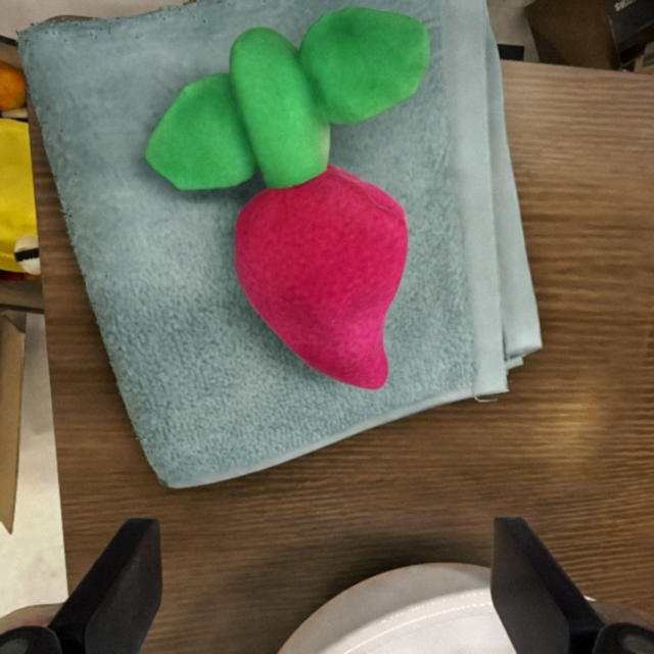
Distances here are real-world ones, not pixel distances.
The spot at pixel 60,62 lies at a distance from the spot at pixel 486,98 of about 5.6 inches.
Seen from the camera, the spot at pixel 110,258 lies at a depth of 7.2 inches.
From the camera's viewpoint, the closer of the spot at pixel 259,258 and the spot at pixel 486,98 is the spot at pixel 259,258.
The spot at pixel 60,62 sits 6.4 inches from the camera.
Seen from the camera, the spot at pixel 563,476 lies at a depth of 10.6 inches.
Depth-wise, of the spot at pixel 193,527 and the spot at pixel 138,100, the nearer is the spot at pixel 138,100.
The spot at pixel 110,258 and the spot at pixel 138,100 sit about 2.1 inches from each other.
